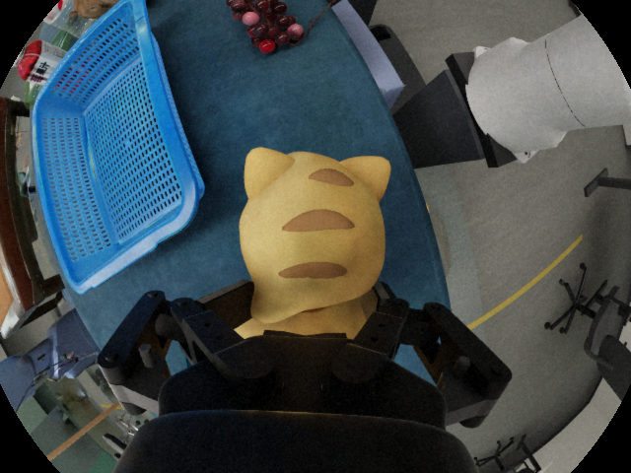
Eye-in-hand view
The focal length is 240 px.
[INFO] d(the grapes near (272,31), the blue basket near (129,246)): 0.29 meters
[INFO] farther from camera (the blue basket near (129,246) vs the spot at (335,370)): the blue basket near (129,246)
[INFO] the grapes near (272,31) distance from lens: 0.21 meters
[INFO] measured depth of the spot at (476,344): 0.07 meters
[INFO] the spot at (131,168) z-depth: 0.27 meters
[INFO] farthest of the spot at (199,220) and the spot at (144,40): the spot at (199,220)
